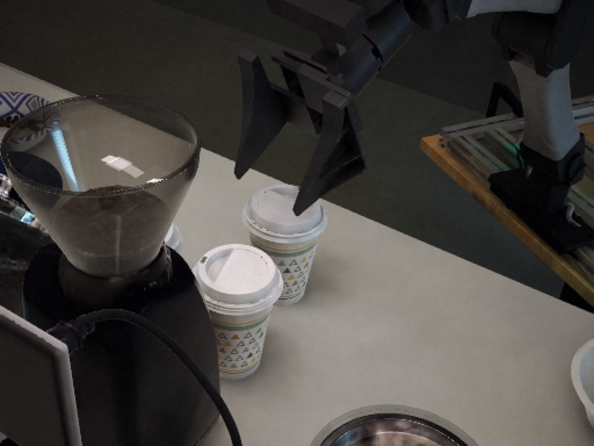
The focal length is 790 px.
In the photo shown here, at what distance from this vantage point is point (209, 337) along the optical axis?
68.0cm

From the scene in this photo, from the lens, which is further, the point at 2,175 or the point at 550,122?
the point at 550,122

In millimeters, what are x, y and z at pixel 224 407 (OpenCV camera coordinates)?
(-50, 126, 539)

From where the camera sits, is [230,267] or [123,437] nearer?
[123,437]

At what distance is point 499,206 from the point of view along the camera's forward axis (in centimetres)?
132.7

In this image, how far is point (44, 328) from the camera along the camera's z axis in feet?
1.976

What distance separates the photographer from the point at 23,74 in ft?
4.291

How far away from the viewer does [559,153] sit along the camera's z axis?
1.107 meters

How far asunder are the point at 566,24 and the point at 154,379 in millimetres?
614

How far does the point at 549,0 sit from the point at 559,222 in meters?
0.429

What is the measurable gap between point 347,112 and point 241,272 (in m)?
0.199

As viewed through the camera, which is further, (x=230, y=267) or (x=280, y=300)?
(x=280, y=300)

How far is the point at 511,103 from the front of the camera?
4.940 ft

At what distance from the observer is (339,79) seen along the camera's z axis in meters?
0.673

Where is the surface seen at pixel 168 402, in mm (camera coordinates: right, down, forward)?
(-107, 150, 660)

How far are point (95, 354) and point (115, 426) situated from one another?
79 millimetres

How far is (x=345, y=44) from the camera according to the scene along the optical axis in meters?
0.647

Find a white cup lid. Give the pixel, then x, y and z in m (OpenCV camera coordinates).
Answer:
[227,273], at (-0.067, 0.049, 0.761)
